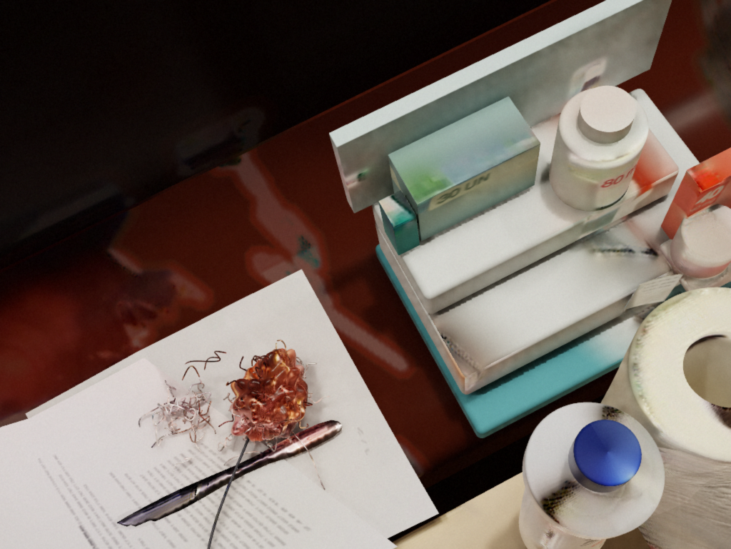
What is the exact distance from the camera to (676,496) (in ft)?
1.74

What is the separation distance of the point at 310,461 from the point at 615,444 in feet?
1.01

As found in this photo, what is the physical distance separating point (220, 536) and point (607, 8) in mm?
463

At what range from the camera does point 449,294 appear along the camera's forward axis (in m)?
0.62

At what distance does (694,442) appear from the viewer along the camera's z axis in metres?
0.46

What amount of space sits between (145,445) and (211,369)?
0.256 feet

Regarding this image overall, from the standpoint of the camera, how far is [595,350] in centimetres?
66.8

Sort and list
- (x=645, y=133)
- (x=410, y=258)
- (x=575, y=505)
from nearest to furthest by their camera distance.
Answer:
(x=575, y=505) < (x=645, y=133) < (x=410, y=258)

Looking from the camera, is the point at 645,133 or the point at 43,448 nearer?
the point at 645,133

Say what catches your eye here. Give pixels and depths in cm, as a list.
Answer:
- green medicine carton [505, 153]: 57.3 cm
- teal medicine carton [407, 235]: 59.4 cm
- white jar [708, 247]: 59.0 cm
- slender dark utensil [215, 483]: 67.7 cm
- pill bottle [607, 145]: 55.0 cm
- white bottle [615, 457]: 42.5 cm

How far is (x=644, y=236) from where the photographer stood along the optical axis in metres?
0.64

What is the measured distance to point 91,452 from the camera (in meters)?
0.69

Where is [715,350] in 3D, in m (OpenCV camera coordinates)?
(0.203, 0.044, 0.510)

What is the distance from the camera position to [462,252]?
0.61 meters

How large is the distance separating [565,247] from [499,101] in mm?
126

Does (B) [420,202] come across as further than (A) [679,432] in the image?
Yes

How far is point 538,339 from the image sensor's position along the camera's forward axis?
62.4 cm

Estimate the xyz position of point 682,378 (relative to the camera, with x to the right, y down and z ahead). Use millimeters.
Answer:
(170, 56, 473)
